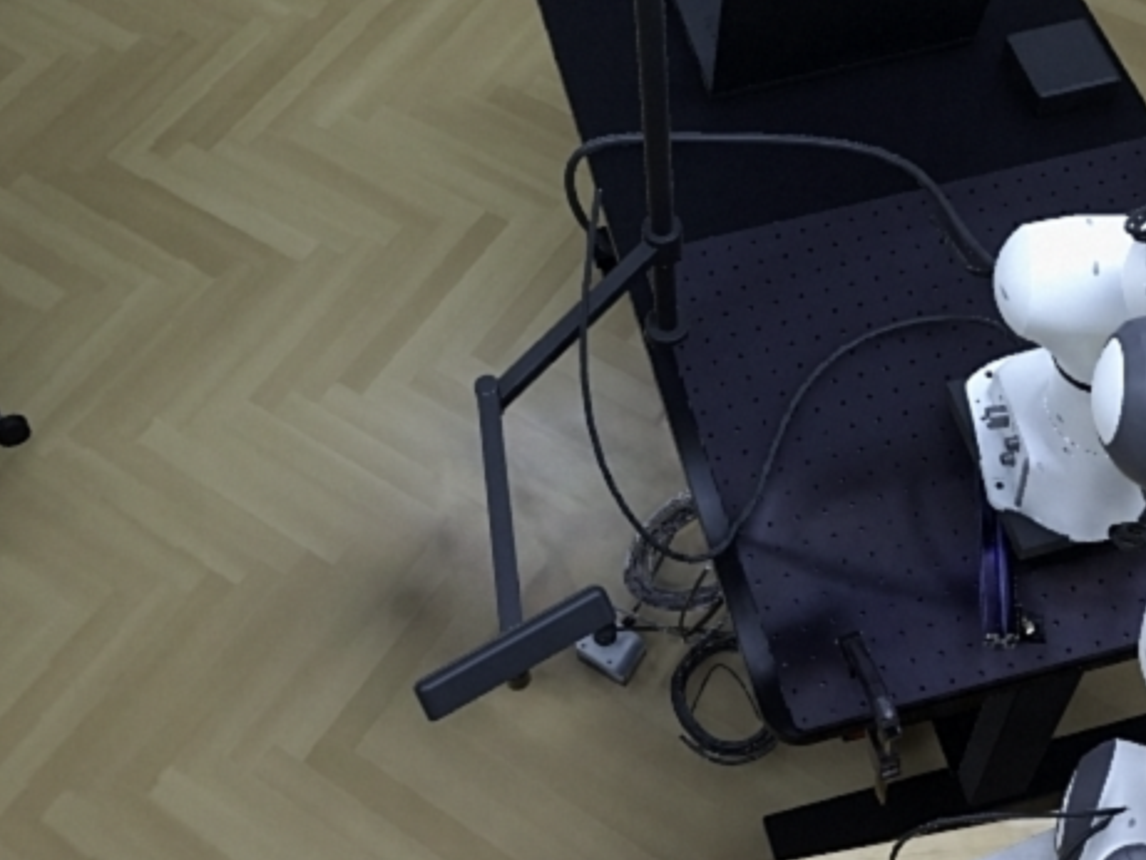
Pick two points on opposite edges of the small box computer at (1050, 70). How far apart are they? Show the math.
Actual size ≈ 11.7 cm
Opposite edges: (1011, 79), (1108, 57)
Size in the image = sqrt((1108 - 1011)^2 + (79 - 57)^2) = 99 px
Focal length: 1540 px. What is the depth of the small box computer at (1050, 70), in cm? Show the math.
Distance = focal length * actual size / size in the image = 1540 * 11.7 / 99 = 182.0 cm
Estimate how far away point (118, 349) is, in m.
2.68
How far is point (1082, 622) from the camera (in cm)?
151.7
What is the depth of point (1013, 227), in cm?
179.5
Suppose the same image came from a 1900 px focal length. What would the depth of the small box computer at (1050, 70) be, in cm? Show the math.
Distance = focal length * actual size / size in the image = 1900 * 11.7 / 99 = 224.5 cm
